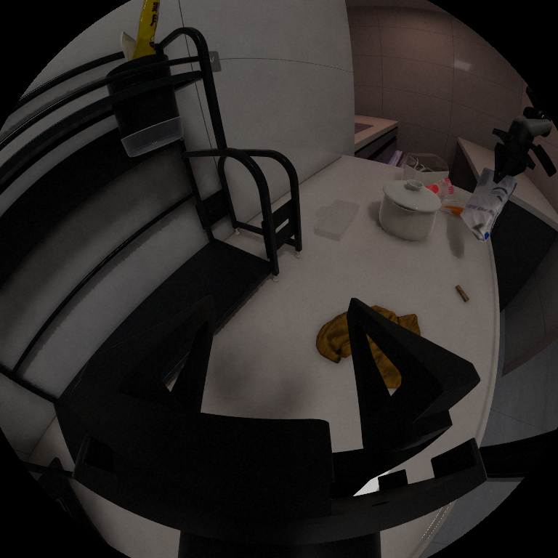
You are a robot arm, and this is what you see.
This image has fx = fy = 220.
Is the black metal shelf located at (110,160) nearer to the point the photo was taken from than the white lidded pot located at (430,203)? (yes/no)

Yes.

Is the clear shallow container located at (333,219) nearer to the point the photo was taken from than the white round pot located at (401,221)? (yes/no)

No.

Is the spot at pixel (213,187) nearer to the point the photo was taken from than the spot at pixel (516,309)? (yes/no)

Yes.

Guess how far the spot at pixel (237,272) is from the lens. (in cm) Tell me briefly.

The z-distance from the camera to the spot at pixel (237,272) is 36.0 centimeters.

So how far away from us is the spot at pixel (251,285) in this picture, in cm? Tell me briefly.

The spot at pixel (251,285) appears at a camera distance of 33.7 centimeters.

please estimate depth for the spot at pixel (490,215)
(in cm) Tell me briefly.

The camera is separated from the spot at pixel (490,215) by 26.0 centimeters.

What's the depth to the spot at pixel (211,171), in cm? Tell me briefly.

From the lens, the spot at pixel (211,171) is about 37.7 centimeters away.

